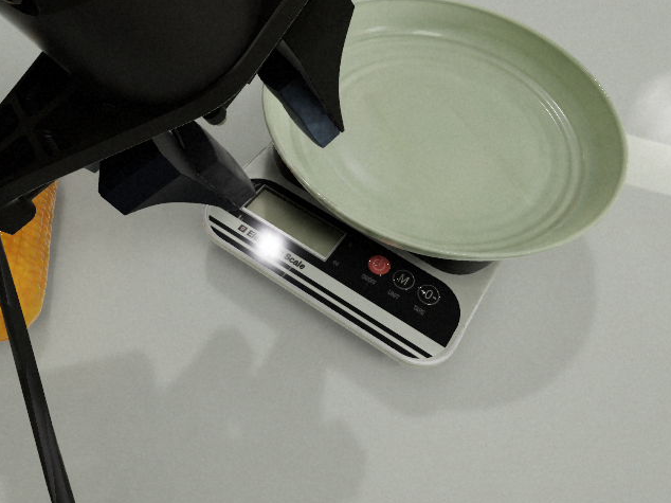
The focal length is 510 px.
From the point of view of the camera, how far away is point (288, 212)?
276 mm

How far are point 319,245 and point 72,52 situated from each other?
6.47 inches

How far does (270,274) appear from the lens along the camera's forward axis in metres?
0.253

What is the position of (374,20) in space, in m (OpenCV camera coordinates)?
(0.024, -0.145, 0.322)

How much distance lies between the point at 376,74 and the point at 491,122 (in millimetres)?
75

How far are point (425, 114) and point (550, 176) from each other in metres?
0.077

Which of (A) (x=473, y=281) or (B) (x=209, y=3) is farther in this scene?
(A) (x=473, y=281)

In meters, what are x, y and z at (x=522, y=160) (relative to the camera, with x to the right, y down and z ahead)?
(0.104, -0.051, 0.287)

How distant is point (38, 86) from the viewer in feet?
0.500

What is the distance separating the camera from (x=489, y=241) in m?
0.252

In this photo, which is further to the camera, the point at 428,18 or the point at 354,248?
the point at 428,18

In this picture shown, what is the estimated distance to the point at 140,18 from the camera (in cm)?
10.9

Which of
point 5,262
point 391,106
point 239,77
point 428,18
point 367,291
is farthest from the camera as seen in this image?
point 428,18

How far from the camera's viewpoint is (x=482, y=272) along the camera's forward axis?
267 mm

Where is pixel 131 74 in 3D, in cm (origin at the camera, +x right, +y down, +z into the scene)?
(-4.8, -4.2, 12.2)

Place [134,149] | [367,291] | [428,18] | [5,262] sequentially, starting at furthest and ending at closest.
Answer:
[428,18]
[367,291]
[134,149]
[5,262]

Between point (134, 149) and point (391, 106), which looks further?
point (391, 106)

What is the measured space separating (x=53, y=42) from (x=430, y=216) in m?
0.184

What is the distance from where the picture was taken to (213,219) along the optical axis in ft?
0.869

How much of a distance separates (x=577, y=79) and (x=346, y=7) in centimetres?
20.4

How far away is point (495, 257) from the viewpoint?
0.221m

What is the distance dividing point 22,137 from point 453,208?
7.49 inches

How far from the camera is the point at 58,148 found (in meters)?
0.144
